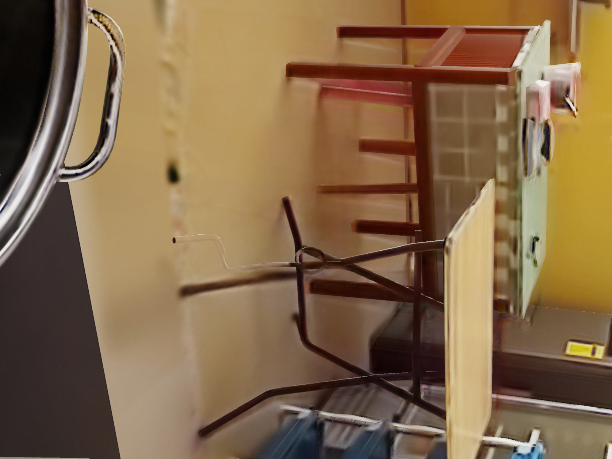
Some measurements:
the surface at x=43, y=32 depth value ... 0.456m
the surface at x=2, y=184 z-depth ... 0.436m
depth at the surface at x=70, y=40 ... 0.458m
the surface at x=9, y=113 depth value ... 0.456m
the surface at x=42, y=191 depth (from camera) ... 0.439m
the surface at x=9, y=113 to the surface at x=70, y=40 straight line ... 0.047m
